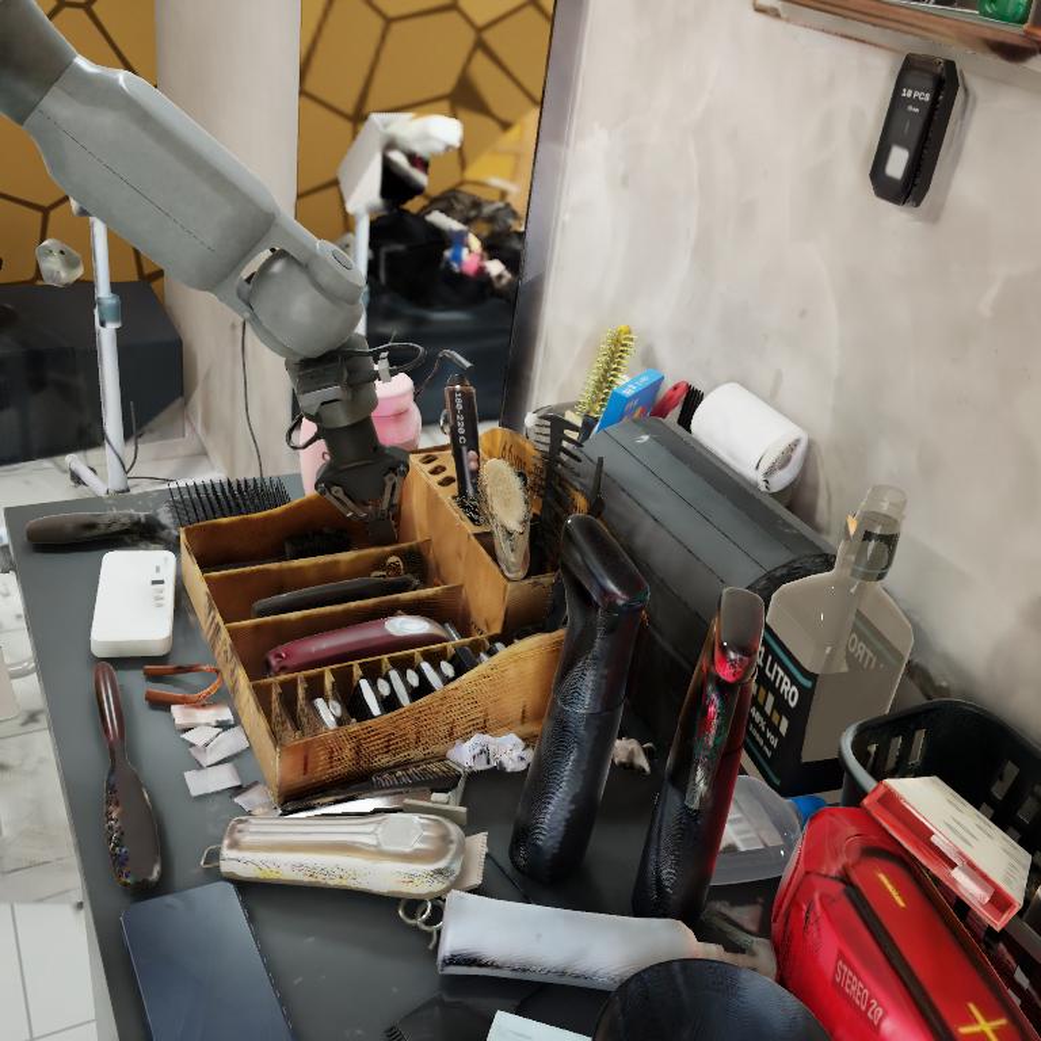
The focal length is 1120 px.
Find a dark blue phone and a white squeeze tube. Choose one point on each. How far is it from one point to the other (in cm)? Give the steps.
Dark blue phone: at (224, 983), depth ~ 70.5 cm
White squeeze tube: at (611, 941), depth ~ 72.1 cm
Difference across the image ~ 24.7 cm
Depth difference = 72.1 - 70.5 = 1.6 cm
Total distance = sqrt(difference across the image**2 + depth difference**2) = sqrt(24.7**2 + 1.6**2) = 24.8 cm
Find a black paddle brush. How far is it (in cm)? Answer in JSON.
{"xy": [163, 521], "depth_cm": 113.5}
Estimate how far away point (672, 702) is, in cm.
93.9
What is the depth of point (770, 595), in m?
0.904
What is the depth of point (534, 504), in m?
1.068
